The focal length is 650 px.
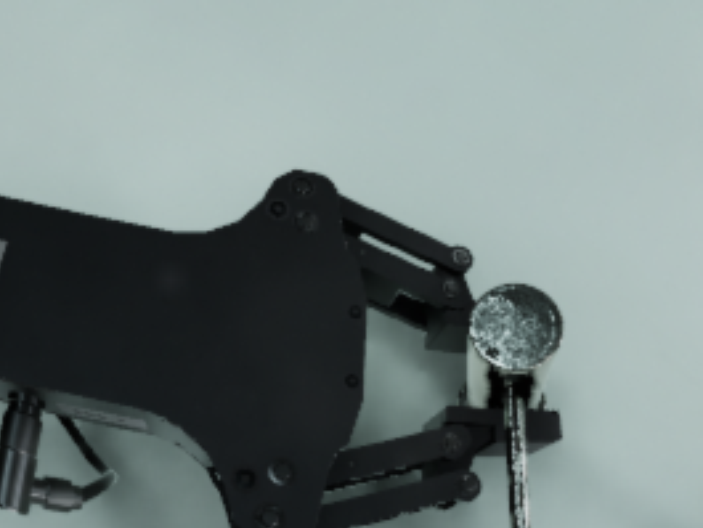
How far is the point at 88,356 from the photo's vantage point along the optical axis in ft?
0.429

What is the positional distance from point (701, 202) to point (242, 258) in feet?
0.519

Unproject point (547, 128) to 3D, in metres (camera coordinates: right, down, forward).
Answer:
(0.072, -0.050, 0.229)

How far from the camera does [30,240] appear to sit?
13.9 centimetres

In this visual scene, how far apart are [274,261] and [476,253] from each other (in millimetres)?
83

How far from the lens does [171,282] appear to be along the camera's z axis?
143 mm

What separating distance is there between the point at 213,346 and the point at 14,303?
1.80 inches

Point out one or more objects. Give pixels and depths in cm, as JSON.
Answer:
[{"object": "cotter pin", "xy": [515, 420], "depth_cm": 12.5}]

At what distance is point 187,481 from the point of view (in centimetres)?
18.9

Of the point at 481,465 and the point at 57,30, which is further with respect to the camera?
the point at 57,30

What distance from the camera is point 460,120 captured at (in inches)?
9.29

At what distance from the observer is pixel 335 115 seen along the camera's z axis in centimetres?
24.6

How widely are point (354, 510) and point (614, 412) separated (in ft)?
0.293

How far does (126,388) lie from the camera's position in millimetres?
130

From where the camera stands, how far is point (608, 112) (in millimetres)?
228

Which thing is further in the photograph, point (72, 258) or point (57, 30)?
point (57, 30)

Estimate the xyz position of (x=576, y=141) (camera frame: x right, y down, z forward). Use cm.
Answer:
(8.2, -4.4, 22.4)
